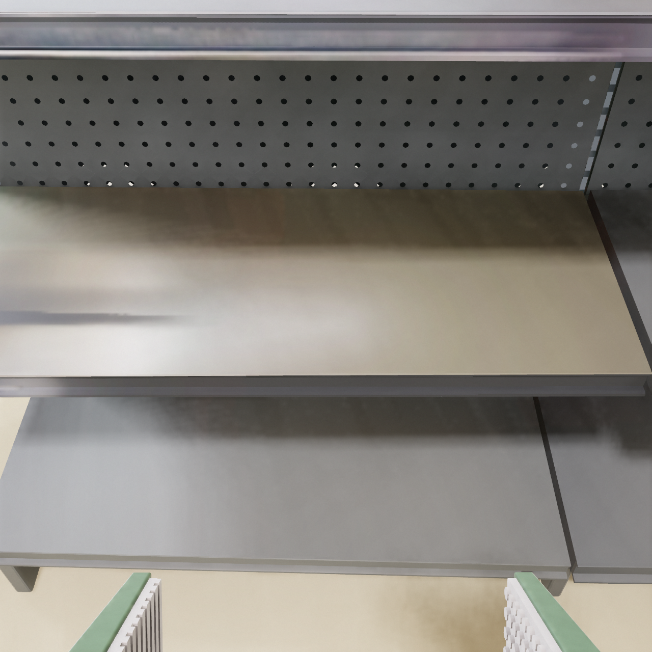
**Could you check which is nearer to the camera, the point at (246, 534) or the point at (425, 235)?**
point at (425, 235)

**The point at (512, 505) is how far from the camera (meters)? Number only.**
0.883

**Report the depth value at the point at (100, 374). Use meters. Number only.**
0.620

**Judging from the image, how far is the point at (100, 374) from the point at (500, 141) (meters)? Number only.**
0.461

